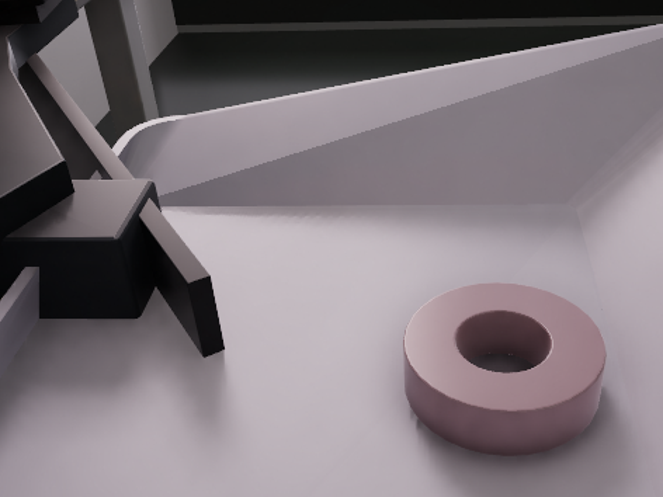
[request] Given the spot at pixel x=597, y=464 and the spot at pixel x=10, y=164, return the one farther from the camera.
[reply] the spot at pixel x=10, y=164
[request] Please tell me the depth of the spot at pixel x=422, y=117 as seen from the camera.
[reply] 34.1 cm
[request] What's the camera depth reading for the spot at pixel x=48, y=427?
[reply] 24.7 cm
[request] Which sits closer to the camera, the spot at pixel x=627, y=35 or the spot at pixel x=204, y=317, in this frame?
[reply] the spot at pixel x=204, y=317
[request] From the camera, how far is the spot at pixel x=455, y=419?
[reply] 22.1 cm
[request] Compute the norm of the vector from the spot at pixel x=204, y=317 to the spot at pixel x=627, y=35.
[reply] 21.2 cm
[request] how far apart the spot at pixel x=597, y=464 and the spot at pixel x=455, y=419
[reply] 4.1 cm
